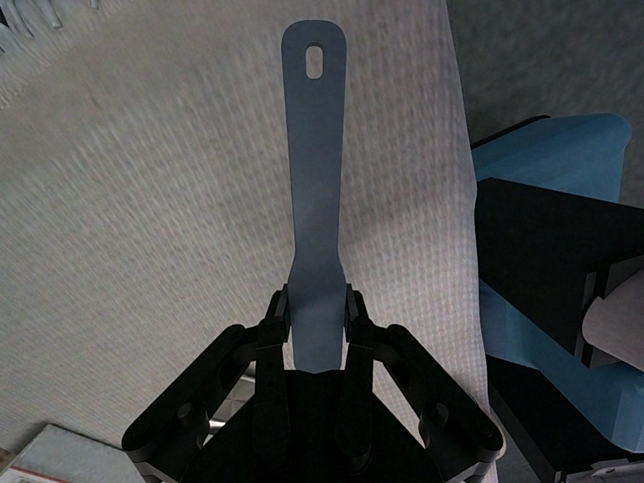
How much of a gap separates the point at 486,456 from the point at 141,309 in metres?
0.29

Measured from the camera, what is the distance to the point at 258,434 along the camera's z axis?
0.07 meters

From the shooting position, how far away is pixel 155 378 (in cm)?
28.0

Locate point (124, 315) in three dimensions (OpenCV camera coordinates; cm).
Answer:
(-21.1, 7.9, 23.6)

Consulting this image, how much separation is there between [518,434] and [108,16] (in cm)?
96.4

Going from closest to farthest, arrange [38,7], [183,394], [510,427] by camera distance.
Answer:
1. [183,394]
2. [38,7]
3. [510,427]

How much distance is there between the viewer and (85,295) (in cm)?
22.4

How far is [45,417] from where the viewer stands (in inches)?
12.06

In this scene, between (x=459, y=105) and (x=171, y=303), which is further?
(x=171, y=303)

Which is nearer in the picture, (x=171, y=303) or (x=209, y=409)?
(x=209, y=409)

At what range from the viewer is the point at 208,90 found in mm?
155

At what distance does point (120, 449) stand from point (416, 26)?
635 mm

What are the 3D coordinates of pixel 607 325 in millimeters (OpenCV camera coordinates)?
(308, 91, 238)

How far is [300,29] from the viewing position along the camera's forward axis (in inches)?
3.21

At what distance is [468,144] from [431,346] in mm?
229

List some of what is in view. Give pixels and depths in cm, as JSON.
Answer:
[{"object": "grey brush", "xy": [316, 194], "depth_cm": 11.1}]

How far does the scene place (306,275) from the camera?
0.13 m

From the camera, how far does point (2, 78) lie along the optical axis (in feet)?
0.49
